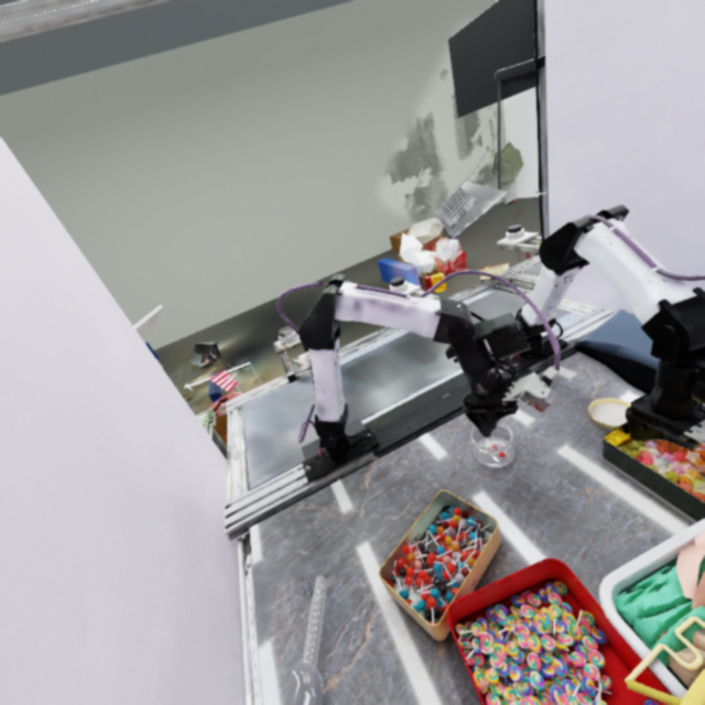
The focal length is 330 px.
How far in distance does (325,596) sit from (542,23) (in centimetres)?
144.1

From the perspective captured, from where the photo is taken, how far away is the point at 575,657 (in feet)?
1.34

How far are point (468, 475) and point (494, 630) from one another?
0.27 meters

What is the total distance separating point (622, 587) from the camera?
0.39 m

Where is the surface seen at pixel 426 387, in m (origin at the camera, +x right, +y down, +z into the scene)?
(0.220, 0.102, 0.963)

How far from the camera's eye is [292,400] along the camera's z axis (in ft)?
3.68

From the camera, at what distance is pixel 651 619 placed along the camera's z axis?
1.141 ft

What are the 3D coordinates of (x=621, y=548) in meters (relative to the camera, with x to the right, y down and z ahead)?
(0.413, 0.300, 0.500)

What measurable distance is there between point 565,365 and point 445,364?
0.32 meters

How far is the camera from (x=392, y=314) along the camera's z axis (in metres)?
0.57

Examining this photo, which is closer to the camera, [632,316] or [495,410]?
[495,410]

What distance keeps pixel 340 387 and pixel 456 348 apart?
266 mm

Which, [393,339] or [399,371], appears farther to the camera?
[393,339]

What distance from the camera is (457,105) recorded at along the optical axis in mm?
1244

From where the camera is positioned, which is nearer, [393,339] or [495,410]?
[495,410]

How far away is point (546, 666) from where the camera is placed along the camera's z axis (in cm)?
41.0

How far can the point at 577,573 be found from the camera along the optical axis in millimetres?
491
